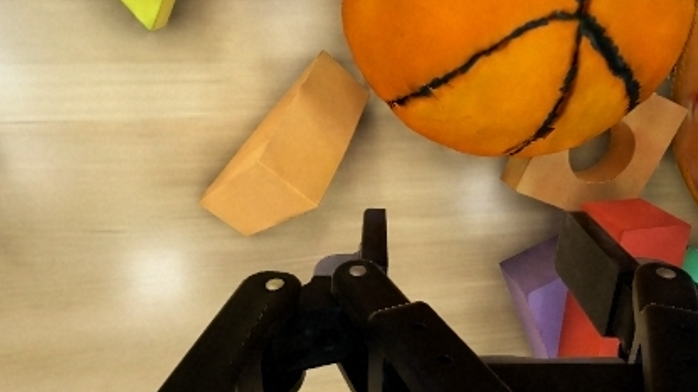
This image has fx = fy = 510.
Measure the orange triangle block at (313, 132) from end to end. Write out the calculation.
Physical size ≈ 10.0 cm
Endpoints: (237, 228), (356, 80)
Size in pixels = √((356 − 237)² + (228 − 80)²) = 190 px
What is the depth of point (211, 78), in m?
0.25
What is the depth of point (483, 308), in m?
0.33
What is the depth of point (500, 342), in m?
0.34
